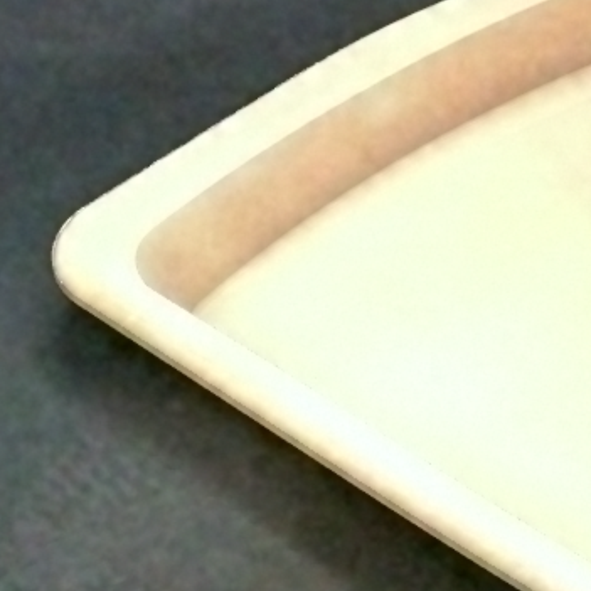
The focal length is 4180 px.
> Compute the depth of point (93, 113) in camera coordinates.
~62.2 cm
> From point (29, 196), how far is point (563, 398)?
~9.4 cm
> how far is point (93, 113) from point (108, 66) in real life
~1.3 cm
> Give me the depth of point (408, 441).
~54.6 cm
